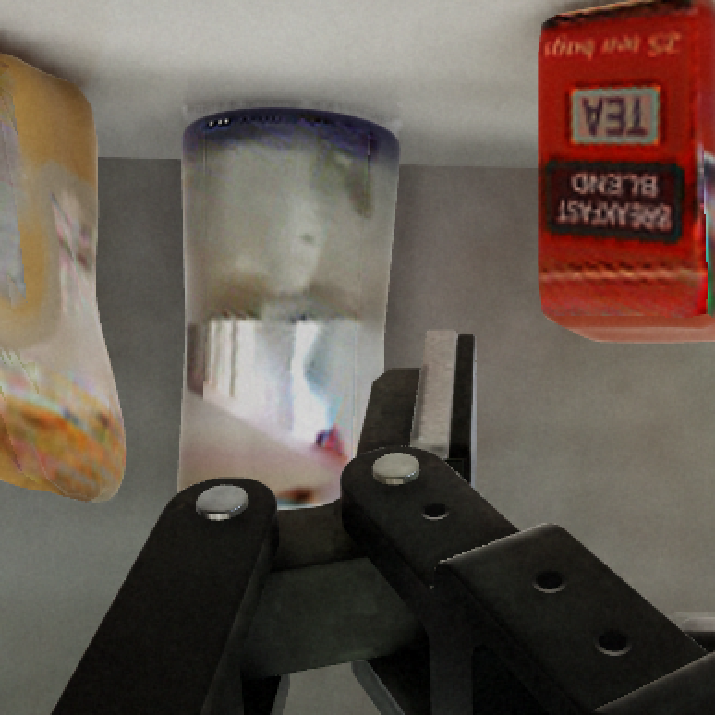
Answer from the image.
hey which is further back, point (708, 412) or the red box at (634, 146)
Point (708, 412).
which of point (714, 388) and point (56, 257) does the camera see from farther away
Point (714, 388).
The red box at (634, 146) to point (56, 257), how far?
Approx. 128 millimeters.
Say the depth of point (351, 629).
Approx. 122 millimeters.
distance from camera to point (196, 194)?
Approx. 307 millimeters.
